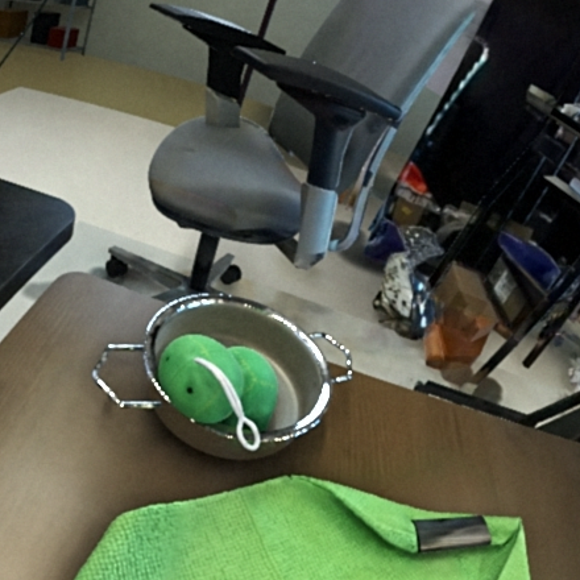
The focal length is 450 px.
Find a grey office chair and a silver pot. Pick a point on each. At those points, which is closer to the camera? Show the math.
Grey office chair: pixel (198, 160), depth ≈ 96.2 cm
Silver pot: pixel (310, 380), depth ≈ 24.4 cm
Comparison: 24.4 < 96.2
Answer: silver pot
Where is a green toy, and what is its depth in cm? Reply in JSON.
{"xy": [207, 378], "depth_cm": 17.9}
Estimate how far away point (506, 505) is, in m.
0.23
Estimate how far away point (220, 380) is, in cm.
17.3
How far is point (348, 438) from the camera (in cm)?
24.1
